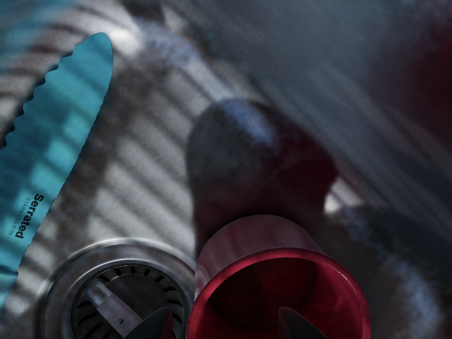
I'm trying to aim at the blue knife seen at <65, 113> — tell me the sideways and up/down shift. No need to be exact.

Left: 9 cm, up: 8 cm.

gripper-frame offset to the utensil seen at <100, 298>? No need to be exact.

Left: 8 cm, down: 5 cm, forward: 10 cm.

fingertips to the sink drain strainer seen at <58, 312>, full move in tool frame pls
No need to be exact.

Left: 11 cm, down: 5 cm, forward: 10 cm.

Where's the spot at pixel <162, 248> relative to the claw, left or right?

Left.

